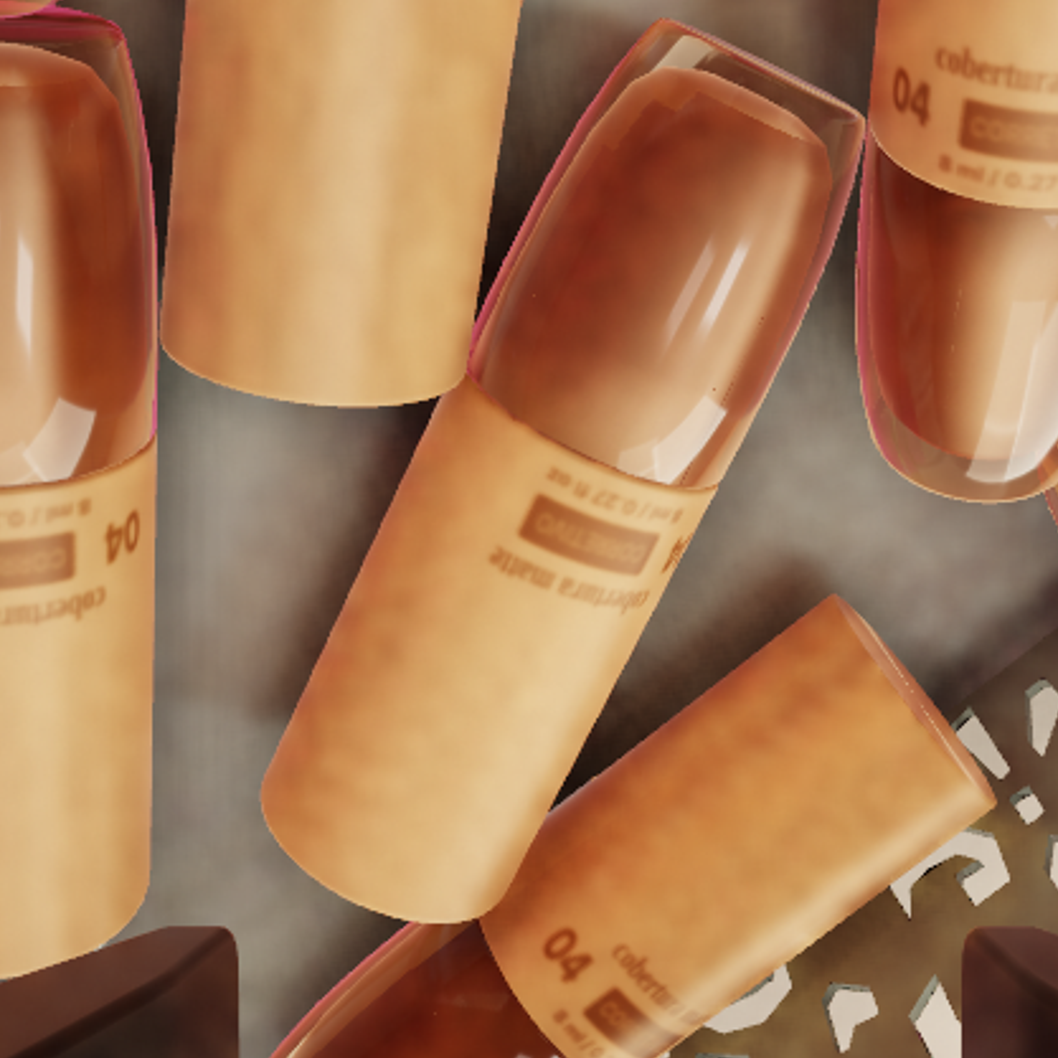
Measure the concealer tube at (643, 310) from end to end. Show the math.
True size ≈ 3.7 cm
Endpoints: (573, 451), (768, 61)
Apparent size = √((768 − 573)² + (451 − 61)²) = 436 px
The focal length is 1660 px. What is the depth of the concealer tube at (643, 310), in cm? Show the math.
Distance = focal length × true size / apparent size = 1660 × 3.7 / 436 = 14.1 cm
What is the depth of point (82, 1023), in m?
0.073
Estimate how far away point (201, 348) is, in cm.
13.9
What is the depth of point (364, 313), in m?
0.136
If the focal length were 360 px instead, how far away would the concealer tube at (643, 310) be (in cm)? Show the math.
Distance = focal length × true size / apparent size = 360 × 3.7 / 436 = 3.1 cm
